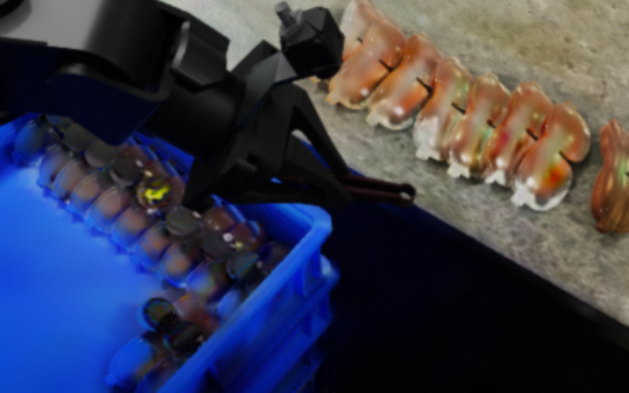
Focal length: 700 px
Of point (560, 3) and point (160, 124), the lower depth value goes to point (160, 124).
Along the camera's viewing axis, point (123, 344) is 65.3 cm out.
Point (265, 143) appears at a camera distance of 40.5 cm.
